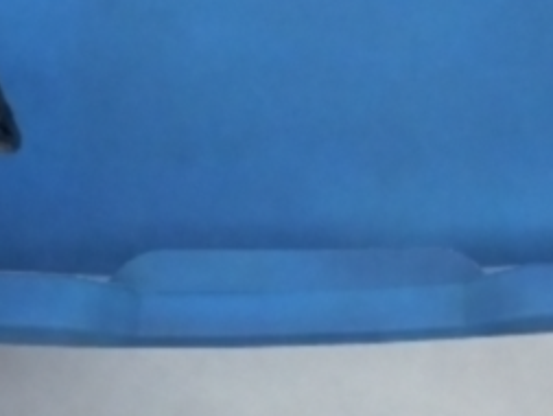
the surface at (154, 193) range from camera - 0.313 m.
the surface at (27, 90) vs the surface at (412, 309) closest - The surface at (412, 309).
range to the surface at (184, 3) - 0.329 m.
